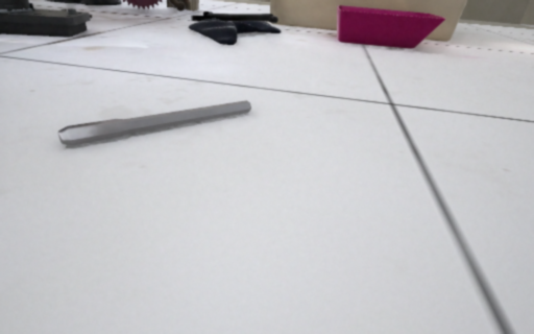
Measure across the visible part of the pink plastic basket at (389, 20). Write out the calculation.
Physical size: about 15.2 cm
Edges: (336, 23), (431, 32)
Size in pixels = sqrt((431 - 336)^2 + (32 - 23)^2) = 95 px
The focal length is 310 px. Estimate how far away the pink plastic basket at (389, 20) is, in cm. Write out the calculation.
Distance = focal length * physical size / size in pixels = 310 * 15.2 / 95 = 49.6 cm
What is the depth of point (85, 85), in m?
0.26
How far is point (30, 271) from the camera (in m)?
0.10
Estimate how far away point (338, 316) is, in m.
0.09
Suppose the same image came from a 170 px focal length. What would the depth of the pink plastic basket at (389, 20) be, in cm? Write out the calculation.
Distance = focal length * physical size / size in pixels = 170 * 15.2 / 95 = 27.2 cm
